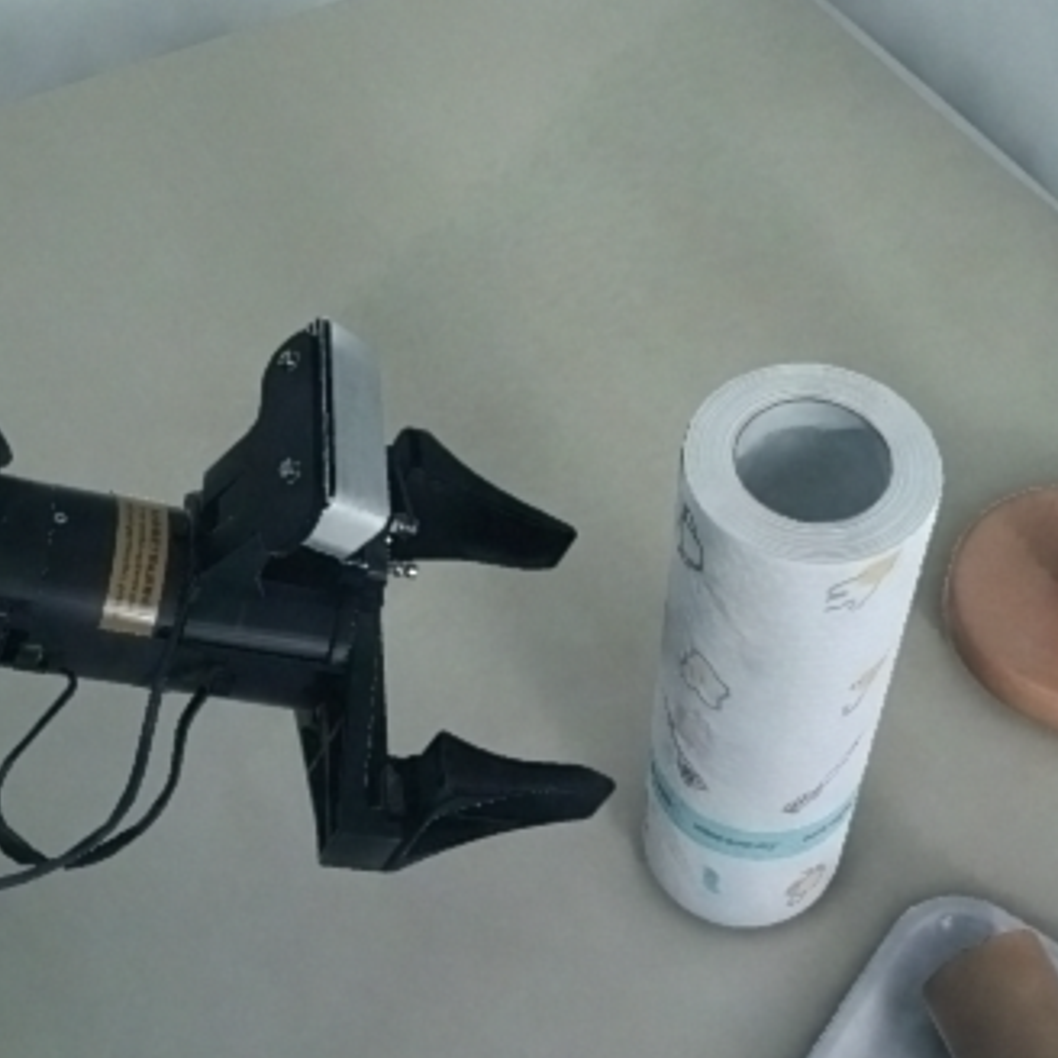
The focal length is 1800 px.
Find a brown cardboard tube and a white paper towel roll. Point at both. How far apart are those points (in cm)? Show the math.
Brown cardboard tube: at (1008, 978), depth ≈ 64.5 cm
White paper towel roll: at (756, 585), depth ≈ 53.7 cm
Difference across the image ≈ 17.7 cm
Depth difference = 64.5 − 53.7 = 10.8 cm
Total distance = √(difference across the image² + depth difference²) = √(17.7² + 10.8²) = 20.7 cm
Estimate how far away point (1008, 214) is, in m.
1.009
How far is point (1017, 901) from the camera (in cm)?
72.4
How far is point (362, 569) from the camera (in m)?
0.550
